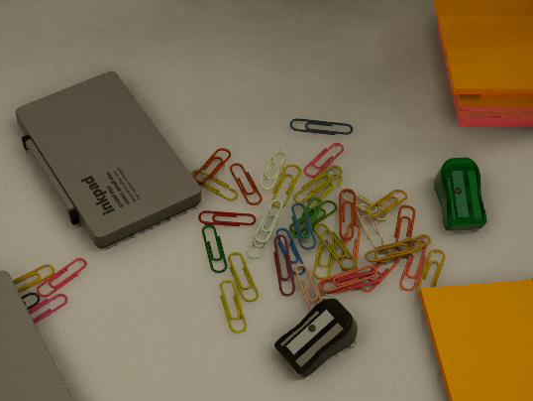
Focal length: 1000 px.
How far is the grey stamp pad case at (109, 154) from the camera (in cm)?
53.3
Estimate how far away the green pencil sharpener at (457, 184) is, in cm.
48.6
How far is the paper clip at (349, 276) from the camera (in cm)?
48.3
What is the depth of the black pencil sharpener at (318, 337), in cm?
43.0
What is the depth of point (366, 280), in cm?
47.6
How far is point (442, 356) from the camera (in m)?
0.444
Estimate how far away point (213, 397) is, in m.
0.439
